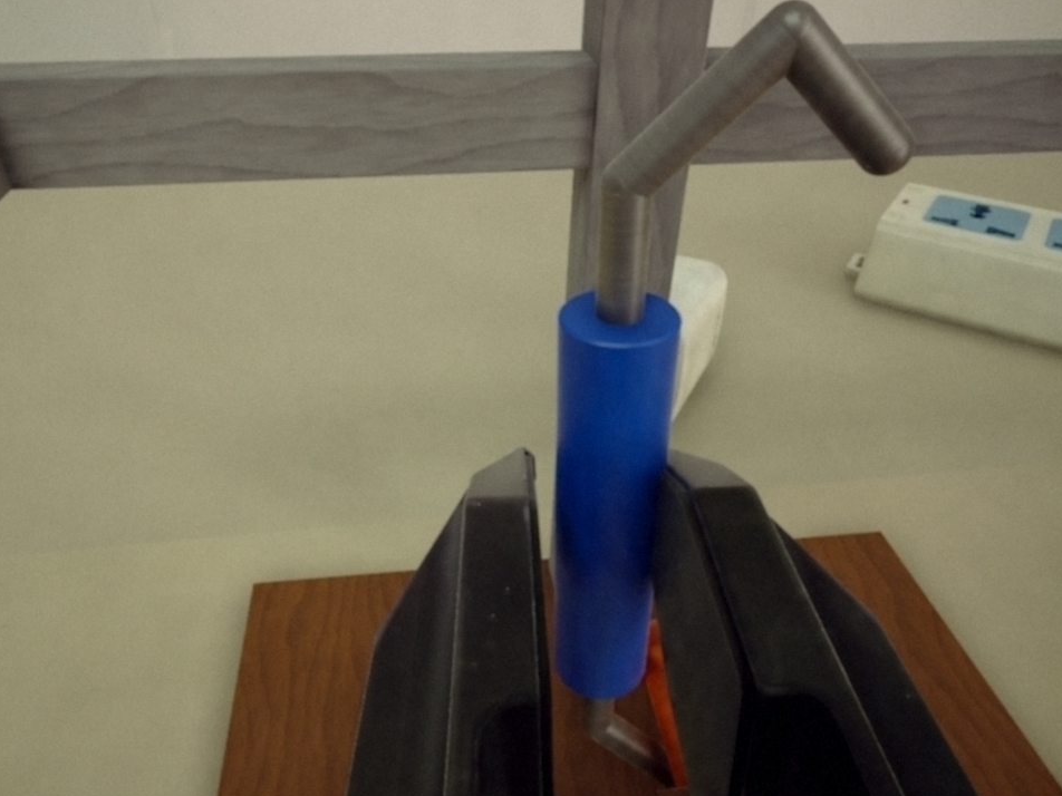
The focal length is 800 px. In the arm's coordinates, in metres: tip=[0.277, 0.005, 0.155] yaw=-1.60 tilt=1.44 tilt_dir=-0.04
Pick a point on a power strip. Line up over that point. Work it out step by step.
Power strip: pixel (972, 274)
Spot straight below the gripper: (566, 773)
Gap right in the picture ≈ 0.160 m
Gap up in the picture ≈ 0.181 m
Picture right, in the arm's axes = (cos(yaw), sin(yaw)) = (cos(-1.60), sin(-1.60)) = (-0.029, -1.000)
Picture up, in the arm's axes = (-sin(yaw), cos(yaw)) = (1.000, -0.029)
Move = gap right × picture right + gap up × picture up = 0.160 × (-0.029, -1.000) + 0.181 × (1.000, -0.029) = (0.176, -0.165) m
New position = tip + move = (0.277, 0.005) + (0.176, -0.165) = (0.453, -0.160) m
Length of the move = √(0.176² + (-0.165)²) = 0.241 m
Lined up to begin with (within 0.02 m)? 0.241 ≥ 0.02, so no
